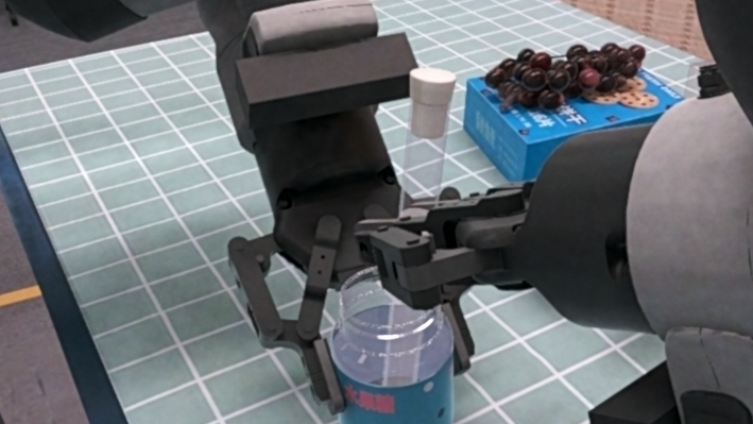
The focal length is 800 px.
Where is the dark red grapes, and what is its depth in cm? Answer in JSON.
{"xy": [543, 88], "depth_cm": 68.2}
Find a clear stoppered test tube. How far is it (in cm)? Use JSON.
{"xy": [423, 158], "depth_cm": 36.7}
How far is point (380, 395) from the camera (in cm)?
40.4
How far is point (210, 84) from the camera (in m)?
0.88
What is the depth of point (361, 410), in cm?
41.6
